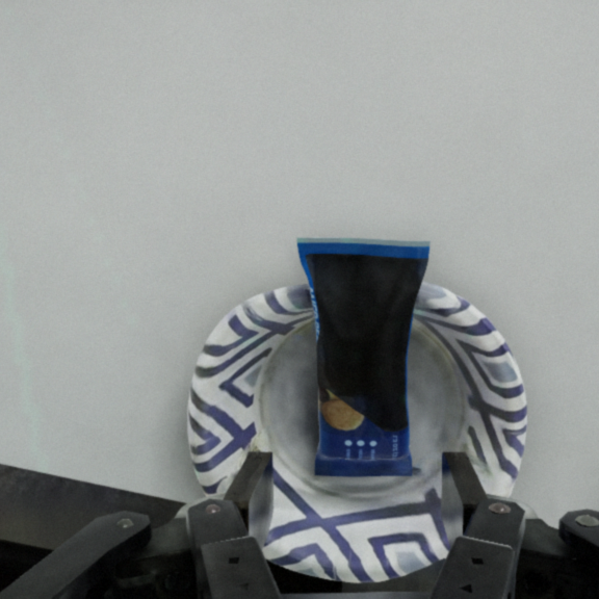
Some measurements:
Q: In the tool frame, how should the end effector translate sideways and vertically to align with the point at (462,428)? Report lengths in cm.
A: right: 4.9 centimetres, down: 1.7 centimetres
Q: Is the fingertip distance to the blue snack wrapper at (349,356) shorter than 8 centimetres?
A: yes
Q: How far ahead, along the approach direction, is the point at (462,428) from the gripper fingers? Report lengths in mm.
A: 93 millimetres
